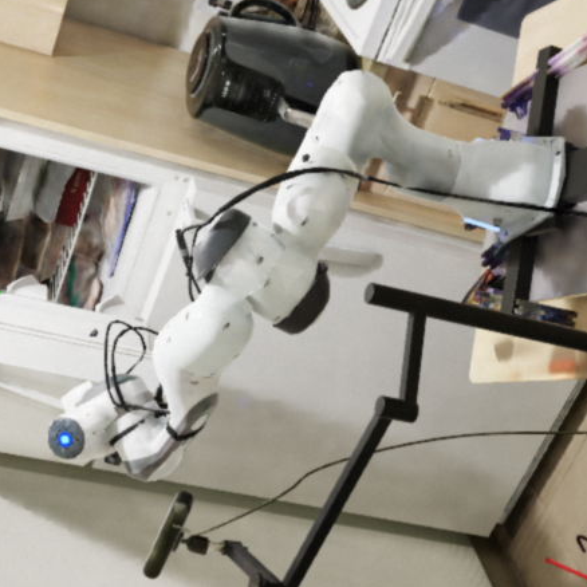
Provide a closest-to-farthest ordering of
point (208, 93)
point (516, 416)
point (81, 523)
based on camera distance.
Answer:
point (208, 93)
point (81, 523)
point (516, 416)

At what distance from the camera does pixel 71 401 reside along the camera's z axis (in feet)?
7.472

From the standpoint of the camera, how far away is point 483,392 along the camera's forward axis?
10.569 feet

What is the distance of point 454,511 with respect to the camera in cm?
341.5

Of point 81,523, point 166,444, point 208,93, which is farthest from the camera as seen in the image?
point 81,523

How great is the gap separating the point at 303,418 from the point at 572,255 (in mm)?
1171

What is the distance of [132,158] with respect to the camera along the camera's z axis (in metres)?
2.826

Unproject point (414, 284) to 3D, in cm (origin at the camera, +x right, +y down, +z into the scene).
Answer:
(27.6, -2.0, 301.8)

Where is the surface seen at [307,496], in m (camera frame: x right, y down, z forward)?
(0.035, 0.507, 3.297)

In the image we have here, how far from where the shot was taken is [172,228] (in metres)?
2.923

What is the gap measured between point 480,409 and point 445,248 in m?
0.463

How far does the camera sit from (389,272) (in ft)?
9.804

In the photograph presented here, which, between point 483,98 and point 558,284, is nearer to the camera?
point 558,284

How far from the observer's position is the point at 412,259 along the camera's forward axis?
298.0 centimetres

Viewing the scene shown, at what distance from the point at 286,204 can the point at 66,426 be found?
0.528 metres

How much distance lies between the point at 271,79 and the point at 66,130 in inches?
17.42

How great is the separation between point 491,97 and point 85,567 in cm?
138.9

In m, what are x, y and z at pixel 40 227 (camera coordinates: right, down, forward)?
(-0.594, -0.156, 3.141)

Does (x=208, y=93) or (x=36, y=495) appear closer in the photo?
(x=208, y=93)

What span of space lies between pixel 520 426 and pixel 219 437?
76.1 cm

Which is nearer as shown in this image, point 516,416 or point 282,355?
point 282,355

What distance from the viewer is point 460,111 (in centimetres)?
301.6

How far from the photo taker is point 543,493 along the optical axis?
3.446 metres
